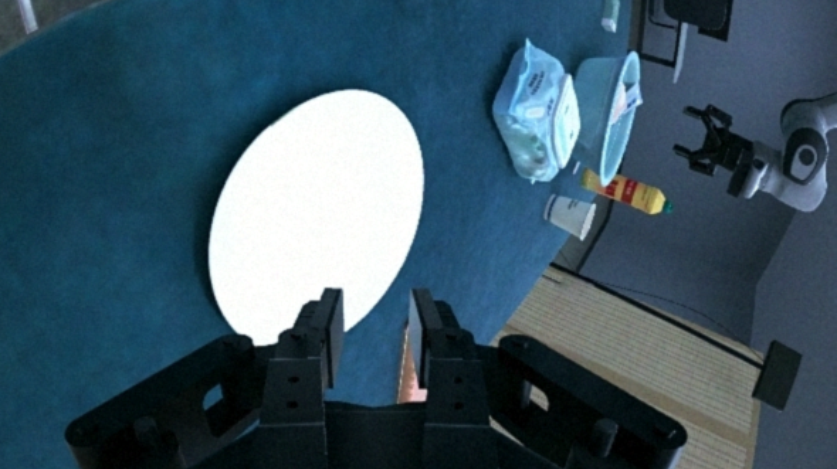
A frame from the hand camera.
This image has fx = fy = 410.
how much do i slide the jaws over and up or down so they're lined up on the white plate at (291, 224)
6.1 centimetres to the left and 0.5 centimetres up, roughly.
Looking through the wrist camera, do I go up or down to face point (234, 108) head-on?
Should be up.
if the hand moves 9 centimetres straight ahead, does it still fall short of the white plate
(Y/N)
Y
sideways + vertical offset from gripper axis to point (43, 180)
In the gripper frame, pointing the fingers straight at point (43, 180) calls for a shift of 16.2 centimetres to the left and 5.7 centimetres up.
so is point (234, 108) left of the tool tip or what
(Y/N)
Y
